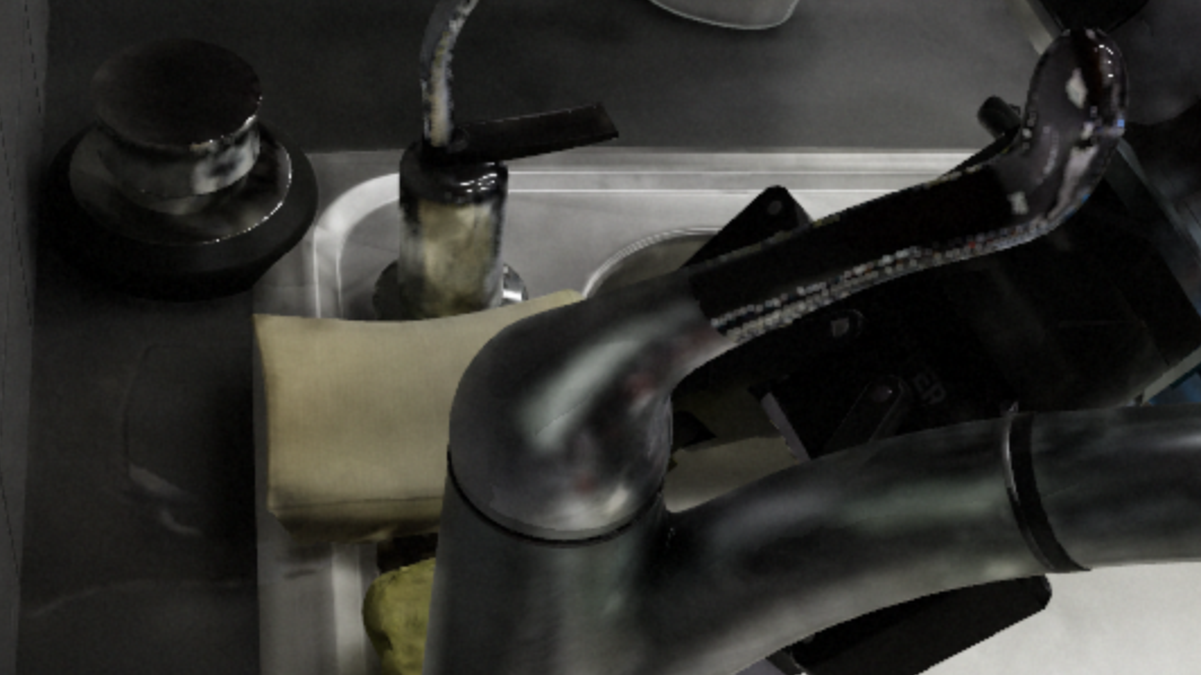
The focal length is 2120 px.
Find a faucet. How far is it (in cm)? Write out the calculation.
Pixel: (597, 389)
Edges: (458, 481), (1123, 131)
Apparent span = √((1123 - 458)² + (481 - 131)²) = 751 px
Actual span ≈ 13.4 cm
Distance from the camera = focal length · actual span / apparent span = 2120 · 13.4 / 751 = 37.8 cm
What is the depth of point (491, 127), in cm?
61.3
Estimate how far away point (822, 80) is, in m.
0.76
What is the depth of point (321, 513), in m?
0.57
